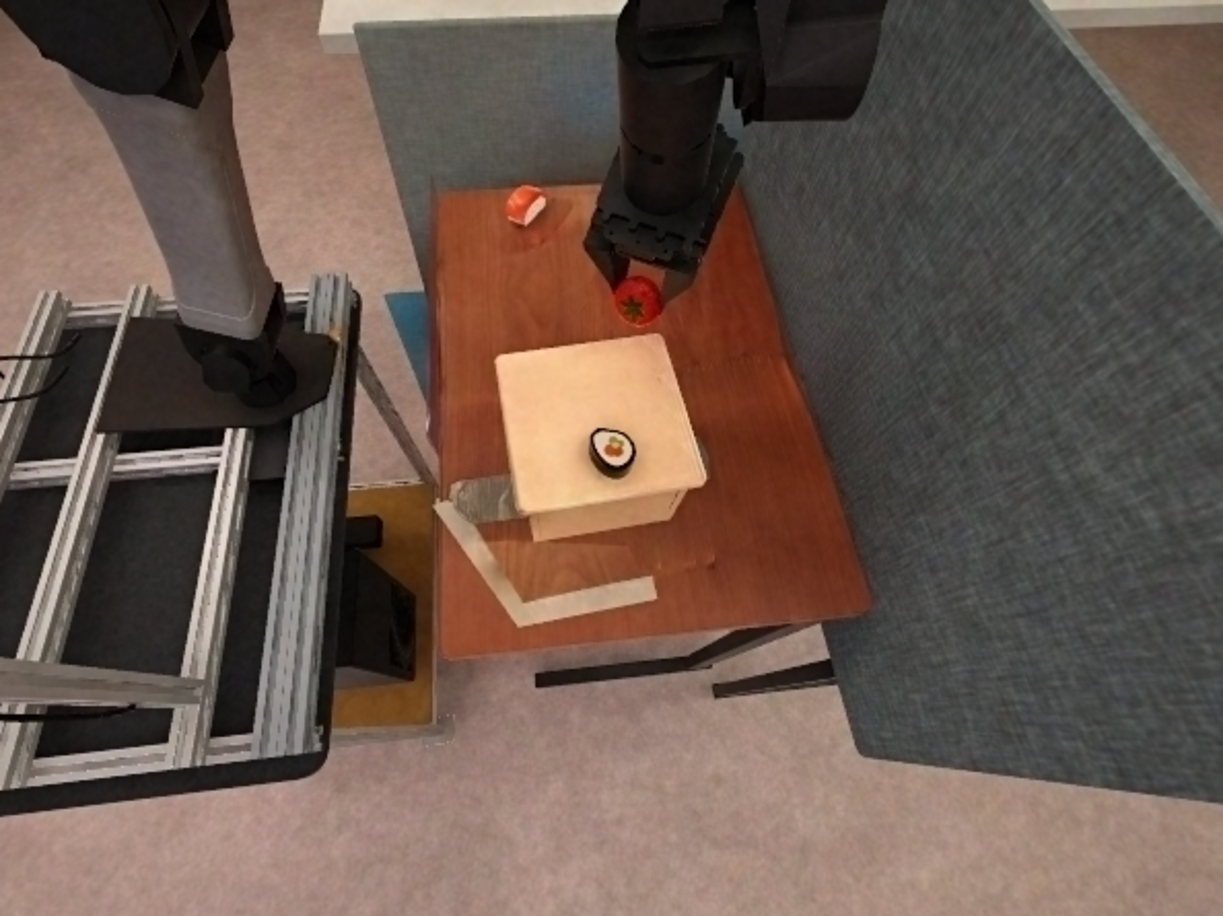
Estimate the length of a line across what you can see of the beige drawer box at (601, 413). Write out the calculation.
Real size ≈ 17.5 cm
Endpoints: (591, 342), (618, 528)
Size in the image = √((618 - 591)² + (528 - 342)²) = 188 px
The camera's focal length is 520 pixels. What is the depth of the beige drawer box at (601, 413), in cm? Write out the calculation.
Depth = focal length · real size / size in the image = 520 · 17.5 / 188 = 48.4 cm
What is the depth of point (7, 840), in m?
0.972
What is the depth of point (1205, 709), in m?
0.243
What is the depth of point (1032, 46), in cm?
29.6
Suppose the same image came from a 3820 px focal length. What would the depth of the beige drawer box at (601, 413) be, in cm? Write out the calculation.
Depth = focal length · real size / size in the image = 3820 · 17.5 / 188 = 355.6 cm
